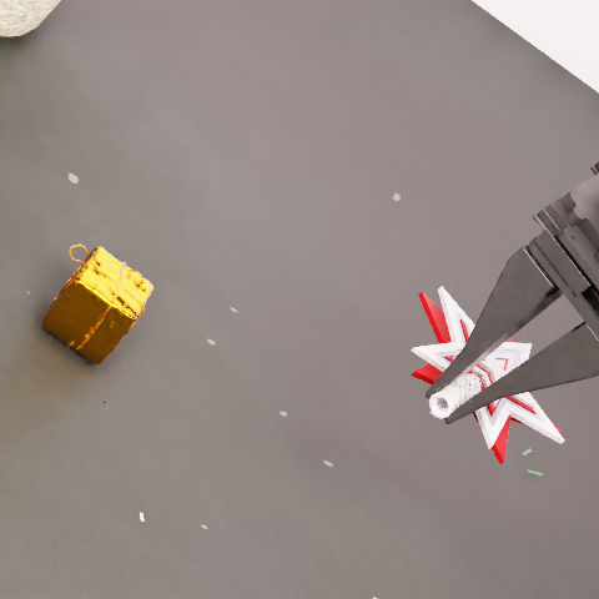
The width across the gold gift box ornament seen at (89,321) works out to 0.04m.
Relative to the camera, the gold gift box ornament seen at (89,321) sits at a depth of 1.49m.
